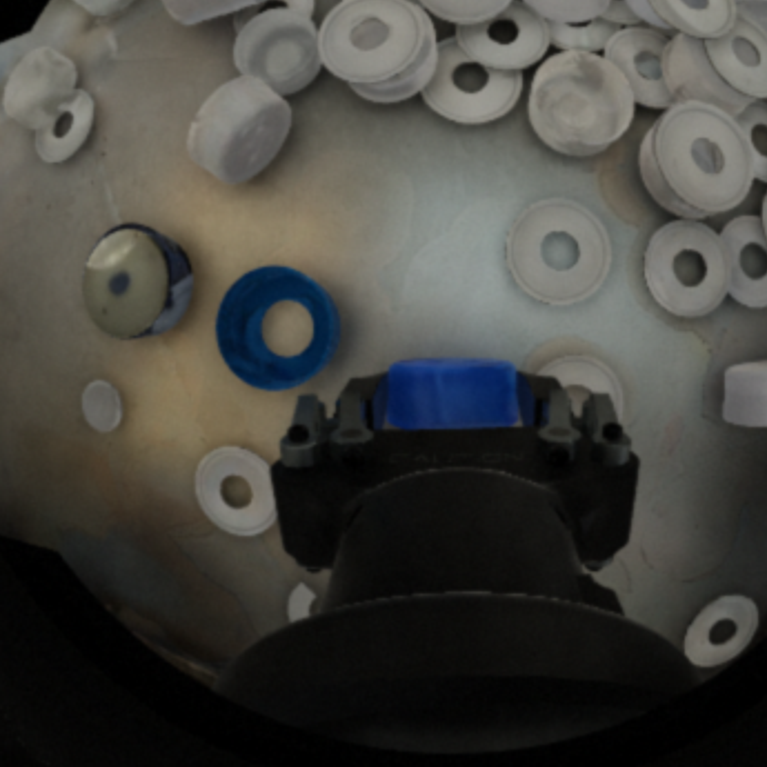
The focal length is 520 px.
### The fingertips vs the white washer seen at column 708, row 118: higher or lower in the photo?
Lower.

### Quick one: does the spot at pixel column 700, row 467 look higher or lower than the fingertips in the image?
Lower.

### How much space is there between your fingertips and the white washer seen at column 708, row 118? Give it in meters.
0.186 m.

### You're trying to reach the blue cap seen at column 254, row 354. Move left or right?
Left.

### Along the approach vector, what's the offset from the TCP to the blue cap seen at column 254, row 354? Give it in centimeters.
2.5 cm.

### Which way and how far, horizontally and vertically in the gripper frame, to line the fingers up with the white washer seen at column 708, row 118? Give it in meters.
Right: 0.132 m / up: 0.129 m.

